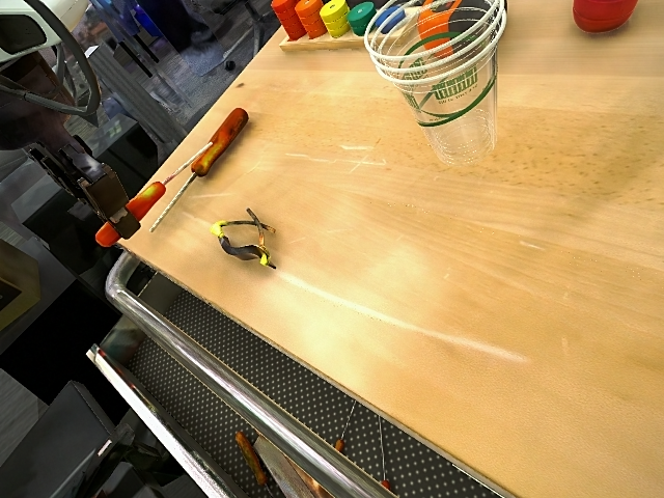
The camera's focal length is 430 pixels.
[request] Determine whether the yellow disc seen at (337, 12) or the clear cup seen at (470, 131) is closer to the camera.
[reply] The clear cup.
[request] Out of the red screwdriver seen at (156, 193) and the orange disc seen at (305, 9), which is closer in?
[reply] The red screwdriver.
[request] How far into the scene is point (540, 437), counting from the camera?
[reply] 0.241 m.
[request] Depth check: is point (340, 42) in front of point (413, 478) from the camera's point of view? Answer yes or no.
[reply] No.
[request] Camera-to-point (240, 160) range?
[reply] 0.536 m.
